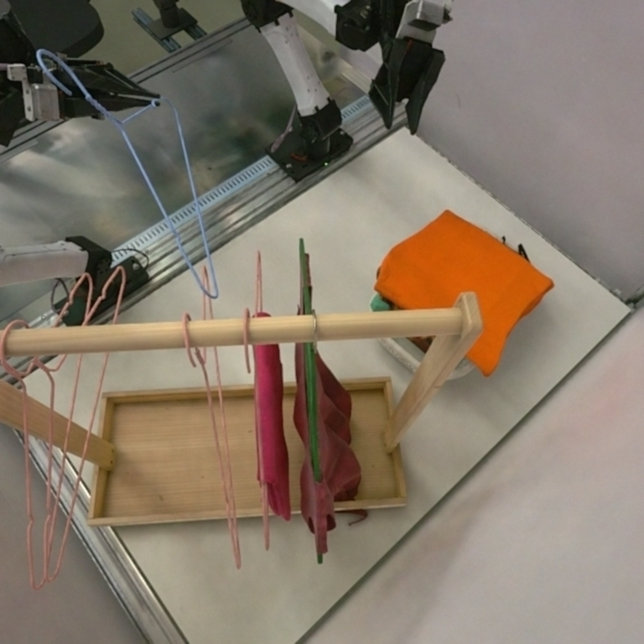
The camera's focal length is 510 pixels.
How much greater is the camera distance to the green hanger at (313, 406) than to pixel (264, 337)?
76 mm
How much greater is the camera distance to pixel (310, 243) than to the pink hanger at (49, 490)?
645 mm
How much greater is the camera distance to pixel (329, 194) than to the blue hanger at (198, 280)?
711 mm
